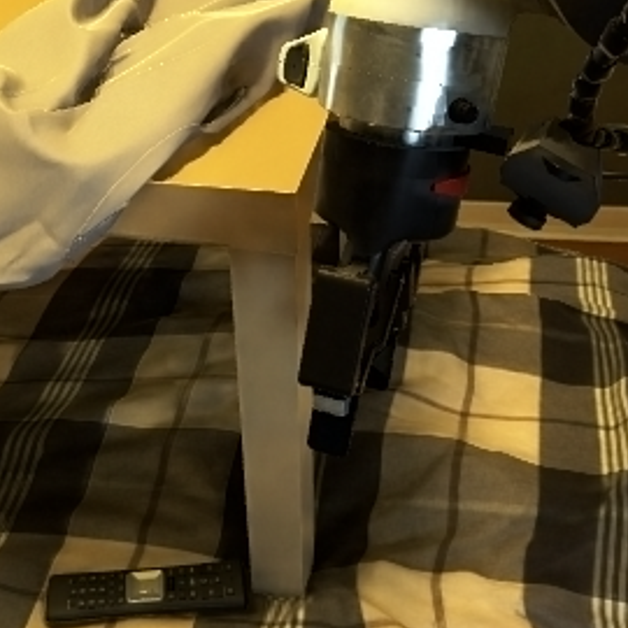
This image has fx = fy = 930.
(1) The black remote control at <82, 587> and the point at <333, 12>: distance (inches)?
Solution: 24.6 inches
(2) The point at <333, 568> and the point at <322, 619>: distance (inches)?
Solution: 2.5 inches
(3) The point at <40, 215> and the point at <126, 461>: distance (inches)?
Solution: 16.6 inches
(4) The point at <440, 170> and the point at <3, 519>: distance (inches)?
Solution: 27.3 inches
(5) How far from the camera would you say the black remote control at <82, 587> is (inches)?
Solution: 34.1 inches
